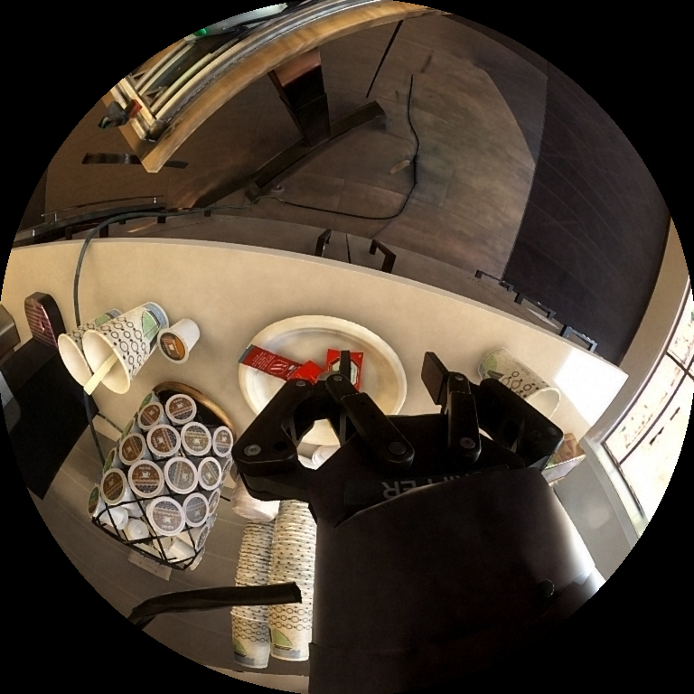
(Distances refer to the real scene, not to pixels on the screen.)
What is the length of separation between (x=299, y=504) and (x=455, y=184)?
1.295m

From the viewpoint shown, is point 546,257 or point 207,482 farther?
point 546,257

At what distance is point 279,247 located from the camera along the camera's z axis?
0.360 metres

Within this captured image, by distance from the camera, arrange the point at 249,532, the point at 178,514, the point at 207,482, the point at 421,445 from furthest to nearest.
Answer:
1. the point at 249,532
2. the point at 207,482
3. the point at 178,514
4. the point at 421,445

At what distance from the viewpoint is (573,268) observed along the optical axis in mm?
1022

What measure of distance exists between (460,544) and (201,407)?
40.9cm

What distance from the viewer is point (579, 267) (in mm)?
1010

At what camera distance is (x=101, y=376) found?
7.46 inches

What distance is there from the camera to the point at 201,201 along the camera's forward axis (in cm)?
87.1

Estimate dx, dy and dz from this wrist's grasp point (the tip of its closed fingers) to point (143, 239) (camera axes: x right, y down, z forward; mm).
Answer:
(-323, -166, 63)

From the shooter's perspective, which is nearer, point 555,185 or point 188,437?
point 188,437

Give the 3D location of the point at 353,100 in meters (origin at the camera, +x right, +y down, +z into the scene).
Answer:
(0.030, -1.076, 0.659)

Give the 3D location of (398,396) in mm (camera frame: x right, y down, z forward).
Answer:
(70, 66, 315)

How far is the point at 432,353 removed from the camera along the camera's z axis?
0.160 meters

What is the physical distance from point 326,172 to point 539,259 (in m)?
1.246

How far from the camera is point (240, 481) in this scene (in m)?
0.362

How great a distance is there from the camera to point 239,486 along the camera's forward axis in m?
0.353

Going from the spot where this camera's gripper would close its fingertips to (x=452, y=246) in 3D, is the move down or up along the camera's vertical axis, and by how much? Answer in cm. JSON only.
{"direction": "up", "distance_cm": 49.8}

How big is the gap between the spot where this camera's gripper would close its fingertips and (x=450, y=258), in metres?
1.099

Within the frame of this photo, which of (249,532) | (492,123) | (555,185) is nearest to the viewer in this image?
(249,532)

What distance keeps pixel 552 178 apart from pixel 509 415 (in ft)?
5.229

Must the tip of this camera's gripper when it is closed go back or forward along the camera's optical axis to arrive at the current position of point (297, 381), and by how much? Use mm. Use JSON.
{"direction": "back", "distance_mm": 55}

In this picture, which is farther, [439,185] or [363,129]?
[439,185]

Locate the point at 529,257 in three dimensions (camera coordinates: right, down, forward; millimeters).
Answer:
(1033, -503, 1022)

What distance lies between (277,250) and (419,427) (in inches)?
10.09

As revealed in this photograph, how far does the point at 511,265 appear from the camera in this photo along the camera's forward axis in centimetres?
105.3

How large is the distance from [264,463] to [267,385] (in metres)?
0.276
